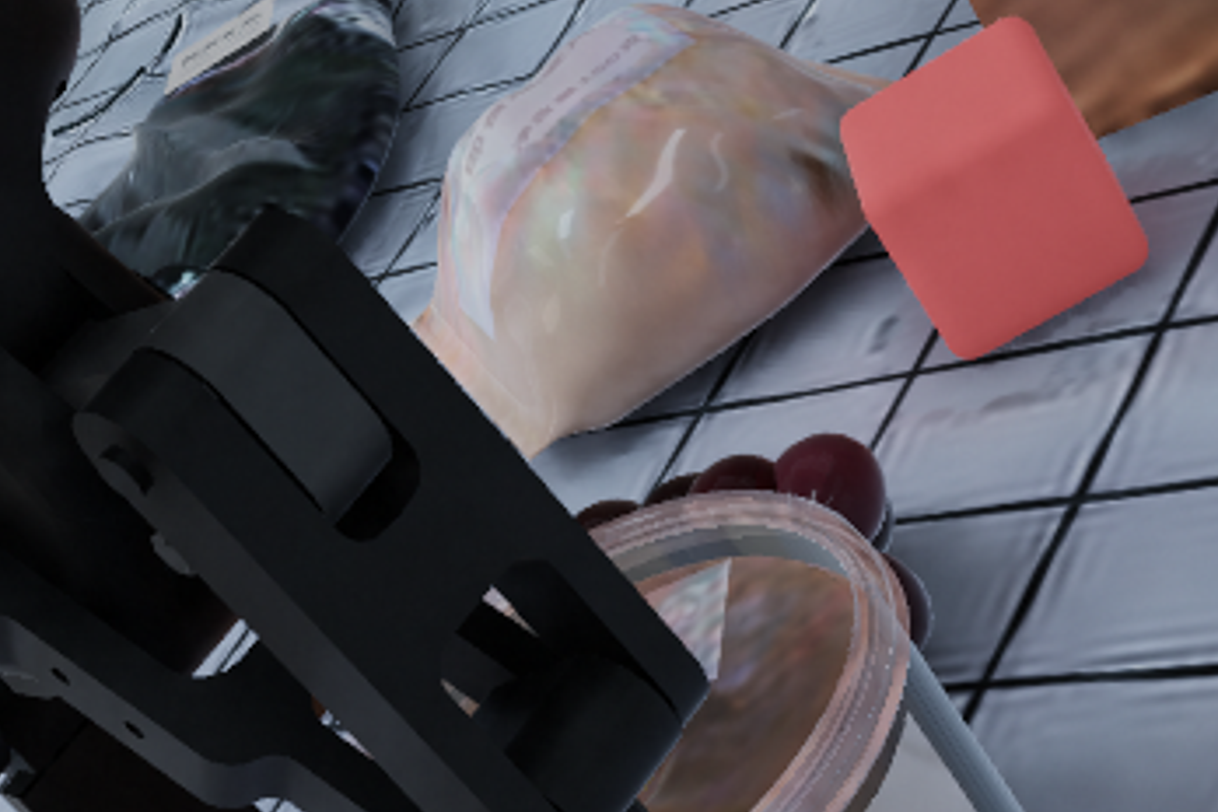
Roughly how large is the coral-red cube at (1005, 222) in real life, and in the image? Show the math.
True size ≈ 4.8 cm
Opposite edges: (919, 70), (1058, 314)
Size in the image = √((1058 - 919)² + (314 - 70)²) = 281 px
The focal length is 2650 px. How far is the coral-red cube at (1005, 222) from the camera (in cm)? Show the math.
Depth = focal length · true size / size in the image = 2650 · 4.8 / 281 = 45.3 cm
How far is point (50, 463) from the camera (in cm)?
23.2
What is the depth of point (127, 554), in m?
0.243
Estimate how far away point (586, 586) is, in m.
0.226
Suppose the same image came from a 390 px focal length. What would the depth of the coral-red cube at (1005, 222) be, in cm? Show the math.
Depth = focal length · true size / size in the image = 390 · 4.8 / 281 = 6.7 cm
